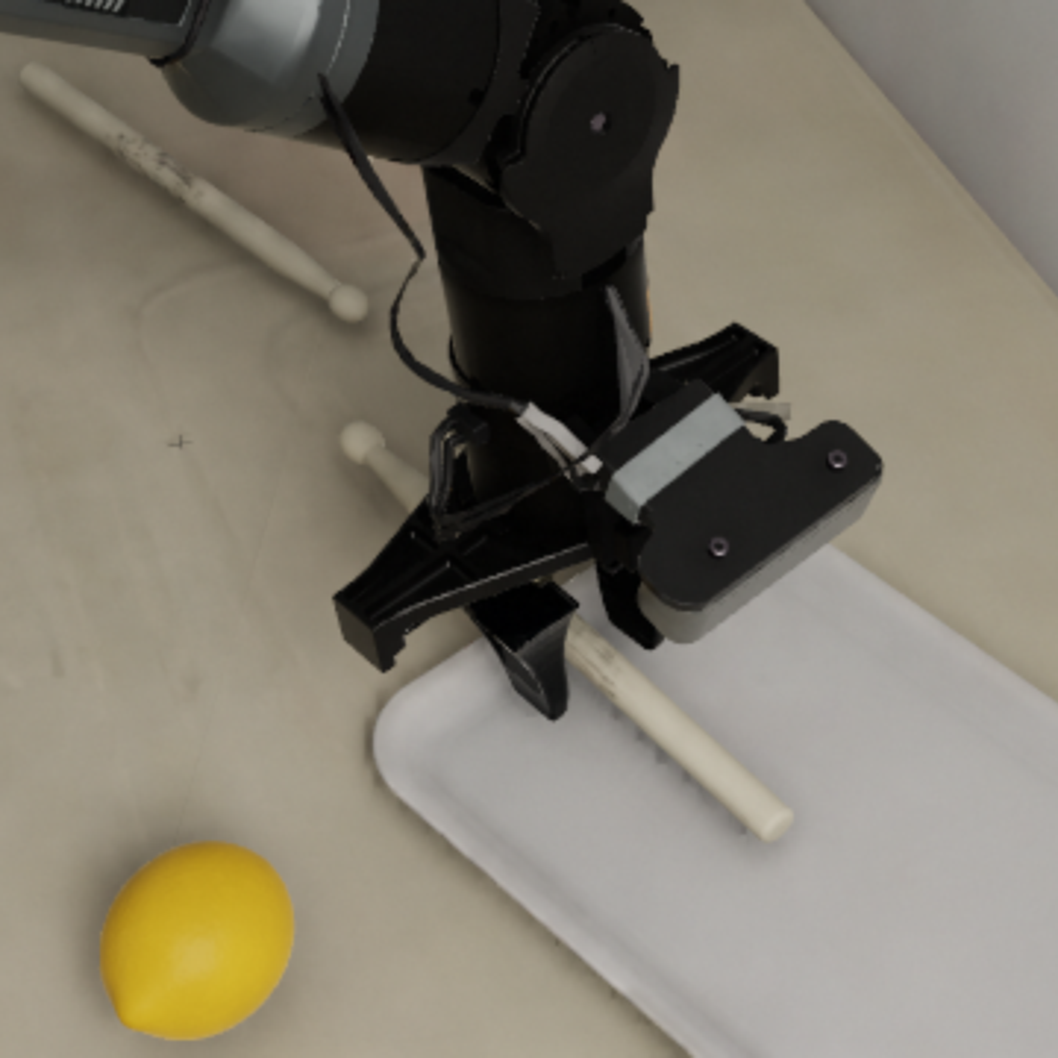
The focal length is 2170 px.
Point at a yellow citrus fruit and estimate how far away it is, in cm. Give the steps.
Pixel: (221, 921)
Edge pixels: (196, 840), (196, 1039)
Apparent size = 1039 - 840 = 199 px
True size ≈ 5.5 cm
Depth = focal length · true size / apparent size = 2170 · 5.5 / 199 = 60.0 cm
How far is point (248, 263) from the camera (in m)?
0.899
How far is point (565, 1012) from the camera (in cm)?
64.4
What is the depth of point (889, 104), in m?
1.034
